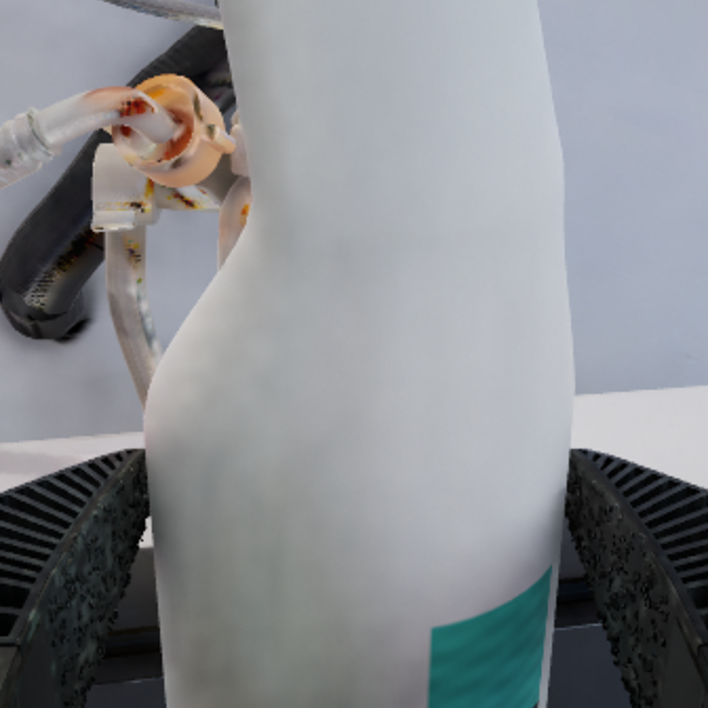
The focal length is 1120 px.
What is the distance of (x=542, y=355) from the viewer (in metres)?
0.172

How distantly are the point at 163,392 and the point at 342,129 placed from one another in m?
0.057

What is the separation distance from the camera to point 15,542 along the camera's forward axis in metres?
0.168

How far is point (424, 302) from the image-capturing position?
15.6 cm

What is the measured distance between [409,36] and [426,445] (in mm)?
58

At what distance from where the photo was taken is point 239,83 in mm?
159

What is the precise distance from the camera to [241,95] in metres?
0.159

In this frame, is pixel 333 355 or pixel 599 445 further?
pixel 599 445

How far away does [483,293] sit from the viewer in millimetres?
159

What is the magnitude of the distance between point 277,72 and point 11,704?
0.089m

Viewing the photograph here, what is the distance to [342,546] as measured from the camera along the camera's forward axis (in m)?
0.169

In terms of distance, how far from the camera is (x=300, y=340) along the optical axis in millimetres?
159

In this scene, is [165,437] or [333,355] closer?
[333,355]

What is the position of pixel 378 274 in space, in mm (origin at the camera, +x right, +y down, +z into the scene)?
(3, -11, 154)

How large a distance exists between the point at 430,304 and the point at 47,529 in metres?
0.069

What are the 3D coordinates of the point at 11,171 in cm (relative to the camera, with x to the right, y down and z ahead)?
(-11.1, -5.9, 36.2)
